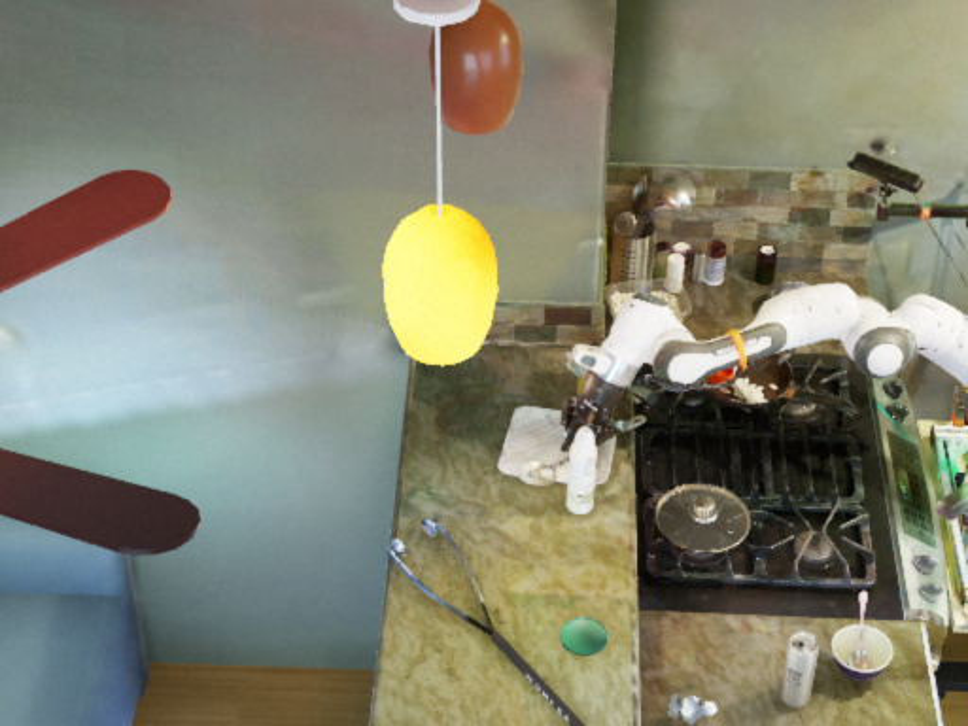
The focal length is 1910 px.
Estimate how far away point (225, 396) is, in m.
4.214
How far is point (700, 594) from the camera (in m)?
3.766
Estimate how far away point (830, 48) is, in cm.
416.4
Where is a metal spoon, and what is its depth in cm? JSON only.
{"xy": [534, 477], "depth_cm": 375.8}
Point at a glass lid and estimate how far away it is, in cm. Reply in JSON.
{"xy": [717, 507], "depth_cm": 383.3}
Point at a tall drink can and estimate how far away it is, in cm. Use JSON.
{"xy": [795, 683], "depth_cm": 351.1}
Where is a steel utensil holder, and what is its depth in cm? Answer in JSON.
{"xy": [630, 263], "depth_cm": 440.0}
